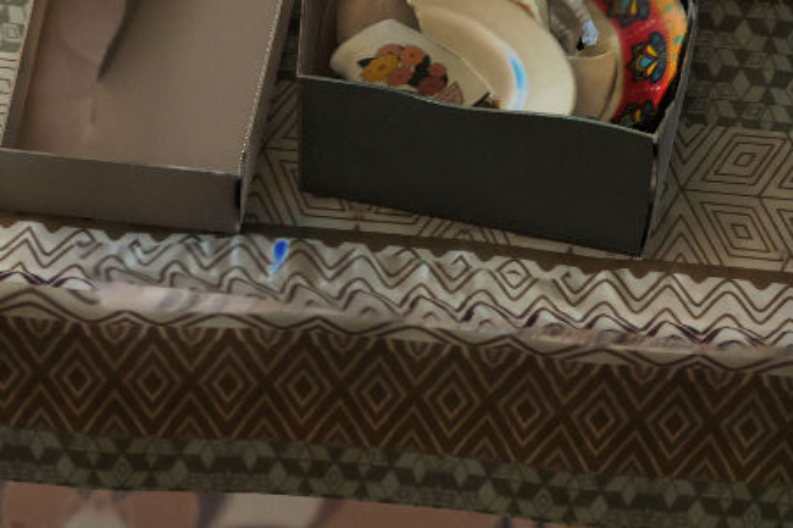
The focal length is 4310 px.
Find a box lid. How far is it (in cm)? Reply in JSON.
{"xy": [172, 65], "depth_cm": 299.0}
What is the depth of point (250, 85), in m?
2.982
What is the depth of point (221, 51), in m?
3.005
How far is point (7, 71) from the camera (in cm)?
298.1
